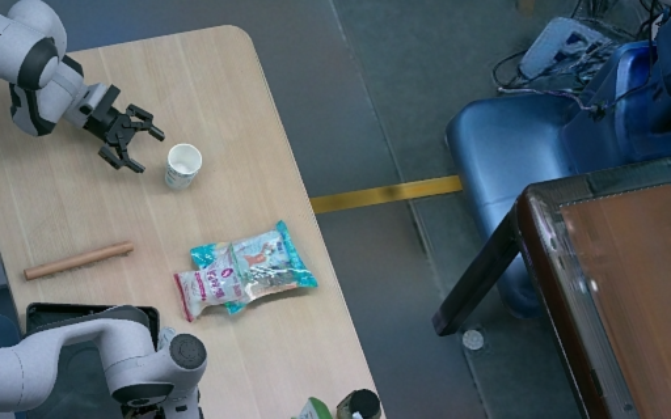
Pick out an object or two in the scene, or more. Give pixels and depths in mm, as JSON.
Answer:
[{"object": "wooden rolling pin", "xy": [109, 249], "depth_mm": 4266}, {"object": "cup", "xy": [174, 180], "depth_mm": 4343}]

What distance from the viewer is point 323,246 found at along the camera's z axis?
4.415 m

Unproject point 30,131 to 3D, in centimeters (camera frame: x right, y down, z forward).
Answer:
(-63.6, -16.3, 418.3)

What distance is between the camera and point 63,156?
14.320ft

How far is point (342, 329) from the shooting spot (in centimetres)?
434.0

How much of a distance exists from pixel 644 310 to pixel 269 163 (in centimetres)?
90.4

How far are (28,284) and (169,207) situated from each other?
14.26 inches

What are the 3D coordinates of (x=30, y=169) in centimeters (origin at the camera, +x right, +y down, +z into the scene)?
(-65.9, -8.6, 433.3)

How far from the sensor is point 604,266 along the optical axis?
4.525 meters

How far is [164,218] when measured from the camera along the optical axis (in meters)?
4.357

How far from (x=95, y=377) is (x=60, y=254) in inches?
11.31

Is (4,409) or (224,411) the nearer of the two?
(4,409)

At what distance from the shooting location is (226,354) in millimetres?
4253

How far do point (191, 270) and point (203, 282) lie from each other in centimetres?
8.8

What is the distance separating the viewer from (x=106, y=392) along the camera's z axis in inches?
163.41

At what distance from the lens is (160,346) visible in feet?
13.445

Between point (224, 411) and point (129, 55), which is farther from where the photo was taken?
point (129, 55)

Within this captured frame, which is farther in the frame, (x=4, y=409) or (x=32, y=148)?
(x=32, y=148)
